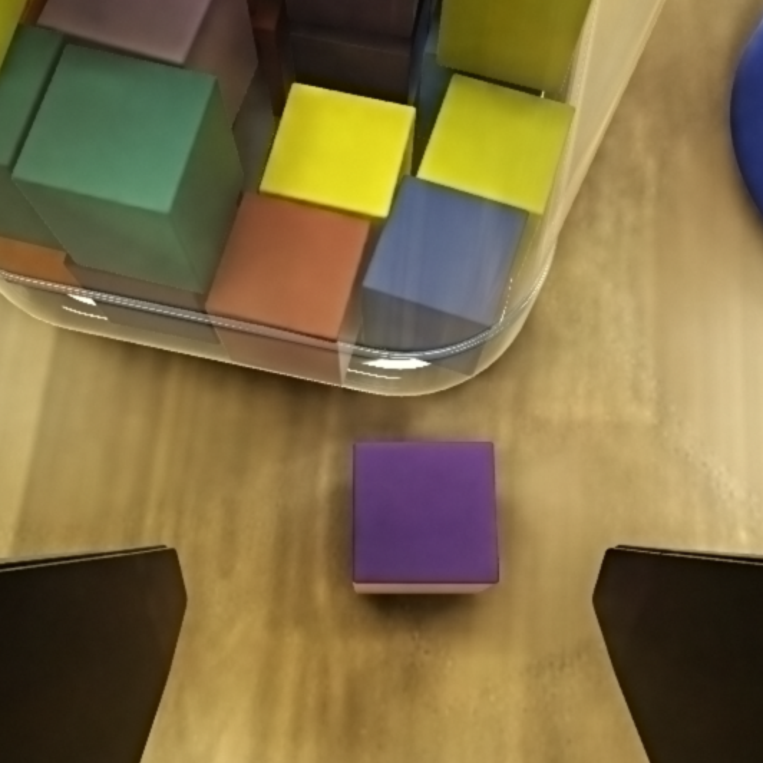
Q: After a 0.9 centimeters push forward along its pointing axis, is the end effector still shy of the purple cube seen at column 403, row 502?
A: Yes
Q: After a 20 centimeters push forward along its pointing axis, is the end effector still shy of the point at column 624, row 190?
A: No
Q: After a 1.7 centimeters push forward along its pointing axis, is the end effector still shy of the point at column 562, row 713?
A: No
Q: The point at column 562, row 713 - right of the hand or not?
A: Yes
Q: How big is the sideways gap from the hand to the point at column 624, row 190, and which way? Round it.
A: My estimate is 6 centimeters to the right.
